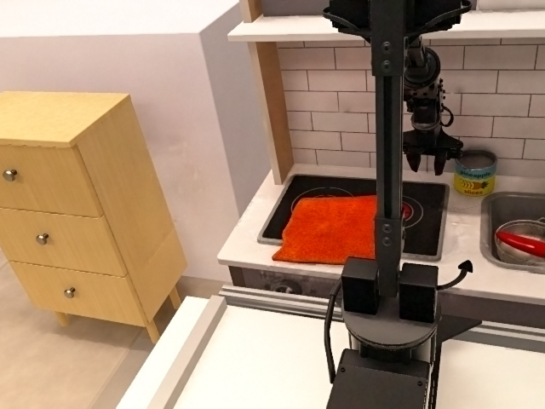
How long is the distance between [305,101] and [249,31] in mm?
205

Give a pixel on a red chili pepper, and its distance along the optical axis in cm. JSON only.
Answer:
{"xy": [544, 248], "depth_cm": 73.2}

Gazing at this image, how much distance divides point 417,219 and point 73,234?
2.447ft

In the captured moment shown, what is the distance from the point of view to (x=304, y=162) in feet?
3.201

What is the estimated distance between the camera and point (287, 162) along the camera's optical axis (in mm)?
947

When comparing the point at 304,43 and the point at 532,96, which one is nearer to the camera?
the point at 532,96

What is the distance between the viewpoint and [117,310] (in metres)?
1.269

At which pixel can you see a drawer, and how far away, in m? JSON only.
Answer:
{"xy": [44, 233], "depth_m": 1.178}

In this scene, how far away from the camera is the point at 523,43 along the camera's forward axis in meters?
0.736

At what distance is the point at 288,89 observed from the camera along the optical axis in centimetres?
90.2

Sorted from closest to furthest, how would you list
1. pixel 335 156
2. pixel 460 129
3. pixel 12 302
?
1. pixel 460 129
2. pixel 335 156
3. pixel 12 302

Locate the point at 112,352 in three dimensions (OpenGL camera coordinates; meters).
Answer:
(-0.409, -0.379, -1.357)

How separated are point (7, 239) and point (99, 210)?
12.51 inches

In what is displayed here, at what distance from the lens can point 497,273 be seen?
2.235 ft

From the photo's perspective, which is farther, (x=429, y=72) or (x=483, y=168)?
(x=483, y=168)

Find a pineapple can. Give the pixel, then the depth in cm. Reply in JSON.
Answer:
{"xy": [474, 162], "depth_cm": 82.6}

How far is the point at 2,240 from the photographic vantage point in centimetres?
125.0

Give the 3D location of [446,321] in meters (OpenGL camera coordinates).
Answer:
(0.210, -0.141, -0.621)

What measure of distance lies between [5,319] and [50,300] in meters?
0.279

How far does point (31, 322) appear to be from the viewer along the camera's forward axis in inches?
58.71
